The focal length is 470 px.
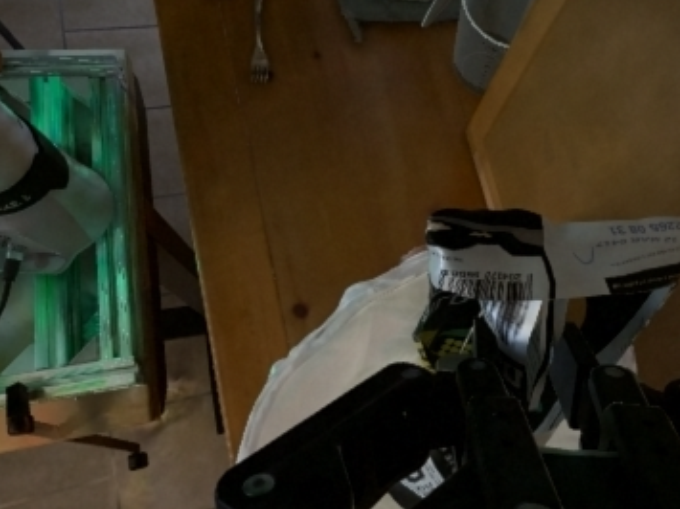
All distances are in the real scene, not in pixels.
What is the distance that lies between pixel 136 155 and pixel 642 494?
2.846 feet

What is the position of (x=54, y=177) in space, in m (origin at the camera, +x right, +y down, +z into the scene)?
(-0.310, -0.081, 0.647)

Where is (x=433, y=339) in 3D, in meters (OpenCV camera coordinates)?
(0.047, 0.042, 0.219)

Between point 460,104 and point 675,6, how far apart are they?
407 mm

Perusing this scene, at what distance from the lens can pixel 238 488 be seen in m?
0.08

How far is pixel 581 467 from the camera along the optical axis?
0.265ft

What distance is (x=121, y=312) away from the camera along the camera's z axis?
705mm

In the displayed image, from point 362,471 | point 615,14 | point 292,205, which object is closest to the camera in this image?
point 362,471

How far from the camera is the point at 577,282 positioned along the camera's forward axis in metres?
0.13

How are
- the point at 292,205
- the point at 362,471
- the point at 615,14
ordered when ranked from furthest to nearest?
the point at 292,205
the point at 615,14
the point at 362,471

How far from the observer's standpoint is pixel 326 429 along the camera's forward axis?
9.8 centimetres

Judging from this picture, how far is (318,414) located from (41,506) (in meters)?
1.56

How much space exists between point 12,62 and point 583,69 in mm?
800

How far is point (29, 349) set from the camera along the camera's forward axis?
695 millimetres

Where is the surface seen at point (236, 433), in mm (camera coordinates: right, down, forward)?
(-108, 206, 555)

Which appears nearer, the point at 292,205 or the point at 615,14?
the point at 615,14

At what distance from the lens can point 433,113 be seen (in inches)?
27.79

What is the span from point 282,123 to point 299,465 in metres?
0.65

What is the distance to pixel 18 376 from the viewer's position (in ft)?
2.24

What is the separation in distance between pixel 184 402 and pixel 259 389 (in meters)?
0.94

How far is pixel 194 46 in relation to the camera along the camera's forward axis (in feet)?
2.42

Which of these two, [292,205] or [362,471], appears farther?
[292,205]
